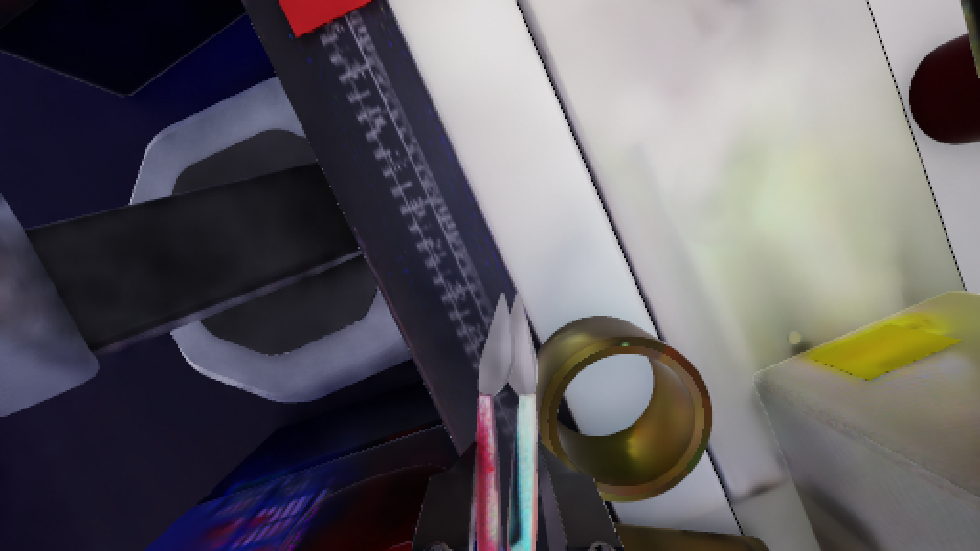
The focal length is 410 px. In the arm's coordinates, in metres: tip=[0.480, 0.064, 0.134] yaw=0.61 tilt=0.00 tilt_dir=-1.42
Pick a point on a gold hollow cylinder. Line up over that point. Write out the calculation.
Gold hollow cylinder: at (667, 416)
Spot straight below the gripper: (500, 373)
Error right in the picture ~ 0.083 m
Error up in the picture ~ -0.013 m
Picture right, in the arm's axes = (cos(yaw), sin(yaw)) = (cos(0.61), sin(0.61)) = (0.820, 0.573)
Picture up, in the arm's axes = (-sin(yaw), cos(yaw)) = (-0.573, 0.820)
Move = error right * picture right + error up * picture up = 0.083 * (0.820, 0.573) + (-0.013) * (-0.573, 0.820) = (0.076, 0.037) m
Goal = tip + move = (0.480, 0.064) + (0.076, 0.037) = (0.556, 0.101) m
Length of the move = sqrt(0.076**2 + 0.037**2) = 0.085 m
Lined up before moving (within 0.02 m)? 0.085 >= 0.02, so no
